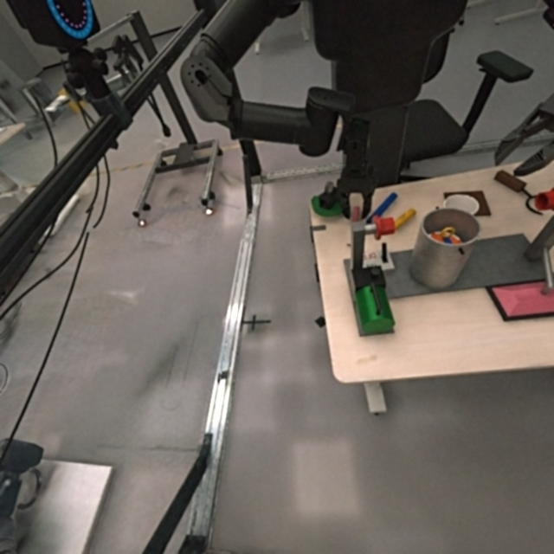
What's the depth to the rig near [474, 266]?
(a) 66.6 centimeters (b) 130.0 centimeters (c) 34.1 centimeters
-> (a)
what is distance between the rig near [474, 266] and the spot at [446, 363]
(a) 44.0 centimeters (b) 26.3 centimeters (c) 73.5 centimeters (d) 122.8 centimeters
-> (b)
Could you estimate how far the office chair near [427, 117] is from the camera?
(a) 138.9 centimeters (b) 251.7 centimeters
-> (a)
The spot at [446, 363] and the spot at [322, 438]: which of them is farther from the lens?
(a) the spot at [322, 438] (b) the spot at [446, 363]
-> (a)
